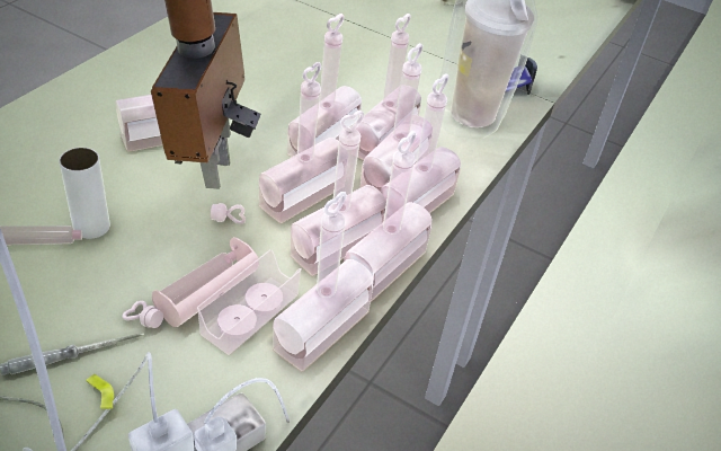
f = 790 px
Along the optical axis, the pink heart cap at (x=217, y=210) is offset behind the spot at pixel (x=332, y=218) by 208 millimetres.
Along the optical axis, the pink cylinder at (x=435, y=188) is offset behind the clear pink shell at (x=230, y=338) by 177 millimetres.
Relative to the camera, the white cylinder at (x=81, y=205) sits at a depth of 862 millimetres.
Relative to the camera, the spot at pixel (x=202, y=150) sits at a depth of 774 millimetres.
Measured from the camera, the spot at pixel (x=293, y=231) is 876 millimetres away.
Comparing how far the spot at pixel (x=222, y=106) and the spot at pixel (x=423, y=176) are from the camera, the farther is the spot at pixel (x=423, y=176).
